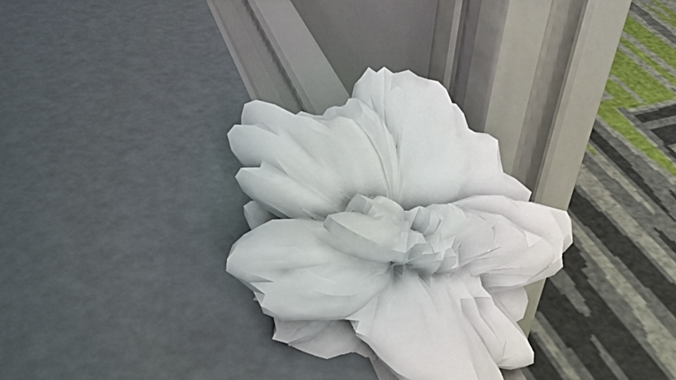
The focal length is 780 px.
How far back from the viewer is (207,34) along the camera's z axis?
0.27 m

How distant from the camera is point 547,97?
0.24 m

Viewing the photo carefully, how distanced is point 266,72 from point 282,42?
0.049ft

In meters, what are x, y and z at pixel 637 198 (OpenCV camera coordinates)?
(0.542, 0.016, 1.420)

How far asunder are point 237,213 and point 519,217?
0.07 m

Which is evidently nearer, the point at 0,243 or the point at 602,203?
the point at 0,243

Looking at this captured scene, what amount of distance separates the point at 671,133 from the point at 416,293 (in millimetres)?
1567

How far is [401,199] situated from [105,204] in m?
0.08

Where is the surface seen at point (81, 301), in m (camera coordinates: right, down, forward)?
(-0.059, 0.025, 0.180)

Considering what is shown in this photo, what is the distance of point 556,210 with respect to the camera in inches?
6.94

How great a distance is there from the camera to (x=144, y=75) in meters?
0.25

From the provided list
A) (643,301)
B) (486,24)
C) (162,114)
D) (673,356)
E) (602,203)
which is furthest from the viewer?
(602,203)

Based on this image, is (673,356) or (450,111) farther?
(673,356)

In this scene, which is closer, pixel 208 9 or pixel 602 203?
pixel 208 9

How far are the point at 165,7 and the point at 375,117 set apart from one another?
14.6 centimetres

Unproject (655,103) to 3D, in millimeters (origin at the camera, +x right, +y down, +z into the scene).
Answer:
(672, -182, 1659)

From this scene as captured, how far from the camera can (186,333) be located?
17.4 cm

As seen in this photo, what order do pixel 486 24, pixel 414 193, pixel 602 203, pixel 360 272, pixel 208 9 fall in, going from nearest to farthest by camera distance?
pixel 360 272, pixel 414 193, pixel 486 24, pixel 208 9, pixel 602 203

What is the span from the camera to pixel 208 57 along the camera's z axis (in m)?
0.26

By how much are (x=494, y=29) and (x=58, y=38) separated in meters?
0.15

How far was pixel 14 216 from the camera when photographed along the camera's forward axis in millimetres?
200

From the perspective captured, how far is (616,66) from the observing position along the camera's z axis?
1.77 meters

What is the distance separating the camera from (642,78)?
5.691ft
